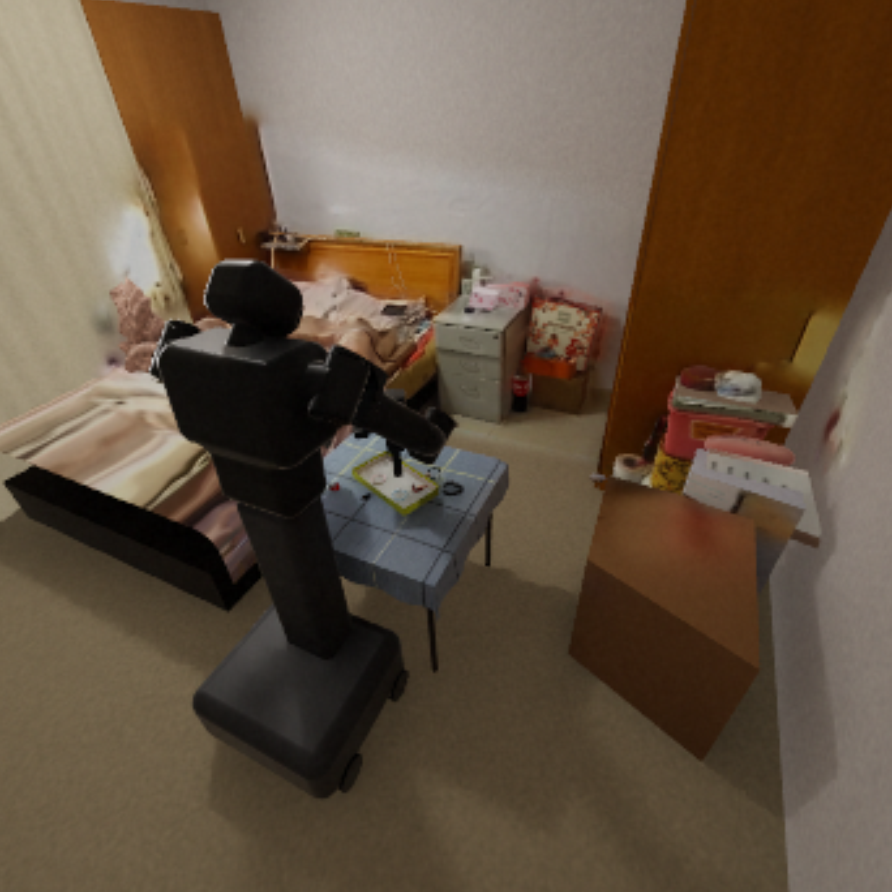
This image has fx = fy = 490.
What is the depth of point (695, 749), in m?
1.414
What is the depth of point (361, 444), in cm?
188.4
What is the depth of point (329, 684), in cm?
139.9
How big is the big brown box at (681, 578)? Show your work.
Actual size: about 68.5 cm
Opposite edges: (646, 719), (700, 503)
Size in the image = sqrt((700 - 646)^2 + (719 - 503)^2) = 223 px
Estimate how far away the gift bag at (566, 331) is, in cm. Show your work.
Actual size: about 37.2 cm
Opposite edges: (529, 322), (594, 339)
Size in the image = sqrt((594 - 529)^2 + (339 - 322)^2) = 67 px
Distance = focal length * actual size / size in the image = 490 * 37.2 / 67 = 272.1 cm
